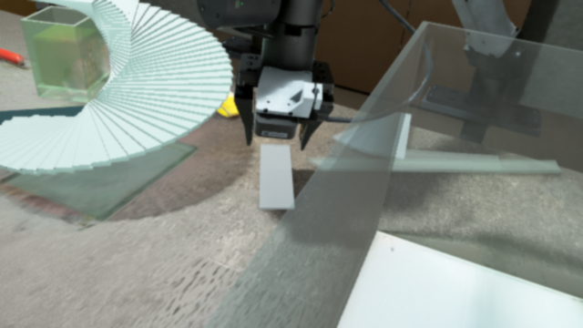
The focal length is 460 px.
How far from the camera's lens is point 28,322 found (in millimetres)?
398

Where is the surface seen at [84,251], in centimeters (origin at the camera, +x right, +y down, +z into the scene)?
(-21.4, 9.1, 47.2)

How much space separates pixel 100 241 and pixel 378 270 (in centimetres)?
29.5

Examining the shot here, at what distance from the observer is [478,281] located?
476 millimetres

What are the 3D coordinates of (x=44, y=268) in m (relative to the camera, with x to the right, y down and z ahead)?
(-0.243, 0.103, 0.449)

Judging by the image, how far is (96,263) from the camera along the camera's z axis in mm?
460

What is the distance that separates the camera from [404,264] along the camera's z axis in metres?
0.49

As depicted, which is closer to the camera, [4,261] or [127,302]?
[127,302]

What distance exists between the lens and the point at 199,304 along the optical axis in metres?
0.43

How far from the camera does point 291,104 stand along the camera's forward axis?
1.444ft

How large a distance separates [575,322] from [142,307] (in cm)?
41.2

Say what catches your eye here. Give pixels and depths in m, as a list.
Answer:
- stacked slat fan sculpture (132,128): 0.523 m

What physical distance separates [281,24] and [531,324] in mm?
377

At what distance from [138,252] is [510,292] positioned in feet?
1.26

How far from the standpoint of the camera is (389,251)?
50.2cm

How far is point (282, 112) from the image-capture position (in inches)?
17.11

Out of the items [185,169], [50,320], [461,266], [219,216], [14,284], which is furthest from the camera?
[185,169]

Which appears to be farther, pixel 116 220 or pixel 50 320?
pixel 116 220
